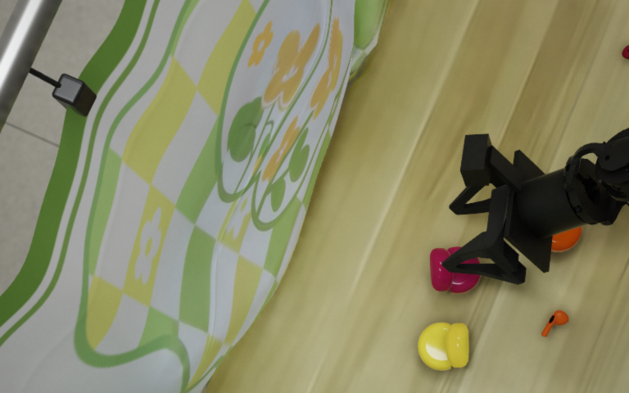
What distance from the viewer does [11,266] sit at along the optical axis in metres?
2.449

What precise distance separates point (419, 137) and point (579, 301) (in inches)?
9.58

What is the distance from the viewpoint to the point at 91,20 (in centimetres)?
251.4

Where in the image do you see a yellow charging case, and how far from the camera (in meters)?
(434, 341), 1.588 meters

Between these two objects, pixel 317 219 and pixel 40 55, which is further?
pixel 40 55

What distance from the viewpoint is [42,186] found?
2469 millimetres

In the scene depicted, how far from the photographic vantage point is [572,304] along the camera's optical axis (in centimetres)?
160.4

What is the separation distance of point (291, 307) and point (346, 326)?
6.2 cm

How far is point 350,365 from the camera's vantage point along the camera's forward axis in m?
1.618

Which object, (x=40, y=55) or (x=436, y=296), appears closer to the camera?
(x=436, y=296)

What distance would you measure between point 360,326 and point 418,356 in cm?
6.8

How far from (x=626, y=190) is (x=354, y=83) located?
409 millimetres

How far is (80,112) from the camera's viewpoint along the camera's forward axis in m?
0.807

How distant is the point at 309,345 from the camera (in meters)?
1.626

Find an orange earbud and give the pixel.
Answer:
(563, 319)

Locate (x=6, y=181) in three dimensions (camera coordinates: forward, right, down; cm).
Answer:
(247.7, -49.5, -2.4)

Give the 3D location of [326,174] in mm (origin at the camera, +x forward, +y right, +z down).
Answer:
(1660, 13, -23)

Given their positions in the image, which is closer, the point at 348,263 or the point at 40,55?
the point at 348,263

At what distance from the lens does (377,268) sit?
1634 mm
